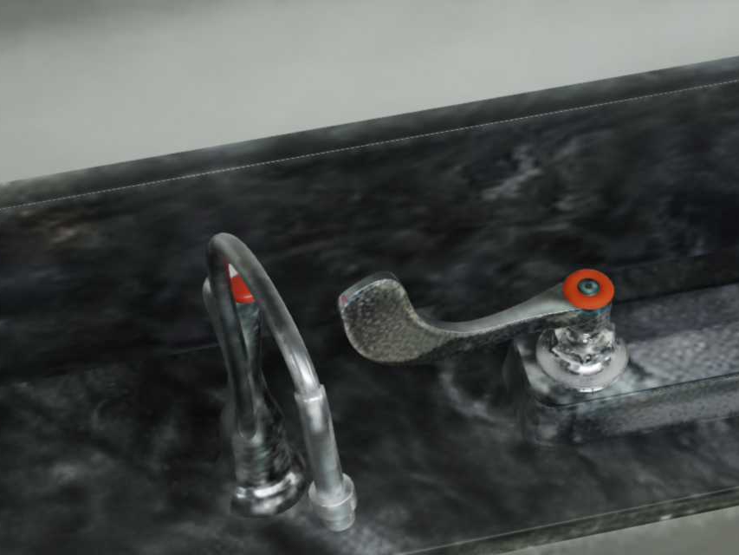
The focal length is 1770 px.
[INFO] extra depth of the point at (x=622, y=248) over the faucet handle near (x=382, y=329) (m): 0.117
[INFO] 3D dist the point at (x=472, y=400) to the faucet handle near (x=382, y=329) (m): 0.096
[INFO] the point at (x=331, y=39) z-depth (m): 0.648
[INFO] estimated depth of the point at (x=539, y=514) (m): 0.681
[INFO] the point at (x=433, y=11) z distance from camera (m): 0.649
[INFO] the point at (x=529, y=107) z distance from camera (m): 0.684
